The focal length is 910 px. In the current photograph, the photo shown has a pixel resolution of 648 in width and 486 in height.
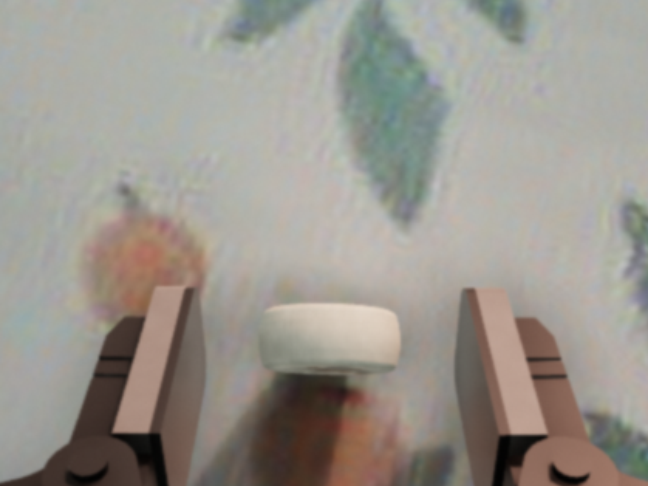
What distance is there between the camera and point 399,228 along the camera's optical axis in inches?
6.84

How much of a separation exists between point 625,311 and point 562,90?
4.5cm

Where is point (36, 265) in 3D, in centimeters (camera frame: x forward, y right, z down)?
(17.4, -5.5, 0.4)

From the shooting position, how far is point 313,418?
16.7cm

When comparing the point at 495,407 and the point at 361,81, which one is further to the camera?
the point at 361,81

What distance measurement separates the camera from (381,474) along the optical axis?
16.4 cm

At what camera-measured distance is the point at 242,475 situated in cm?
16.5

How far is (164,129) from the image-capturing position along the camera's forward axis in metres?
0.179

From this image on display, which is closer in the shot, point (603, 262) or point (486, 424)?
point (486, 424)

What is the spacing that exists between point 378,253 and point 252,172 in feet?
0.095

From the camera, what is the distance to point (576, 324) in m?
0.169

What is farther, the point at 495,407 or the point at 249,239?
the point at 249,239

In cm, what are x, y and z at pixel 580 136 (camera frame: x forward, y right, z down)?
(17.7, 5.0, -2.0)

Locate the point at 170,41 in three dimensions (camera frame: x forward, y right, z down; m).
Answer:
(0.183, -0.030, -0.040)

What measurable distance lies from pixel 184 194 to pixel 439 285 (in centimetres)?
5.2

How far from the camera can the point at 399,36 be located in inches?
7.16

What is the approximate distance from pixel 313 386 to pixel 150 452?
0.048 metres

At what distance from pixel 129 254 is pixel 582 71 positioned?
0.311 feet

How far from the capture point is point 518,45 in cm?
18.1

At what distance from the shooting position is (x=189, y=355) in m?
0.147

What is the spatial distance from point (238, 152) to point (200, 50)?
2.3 centimetres
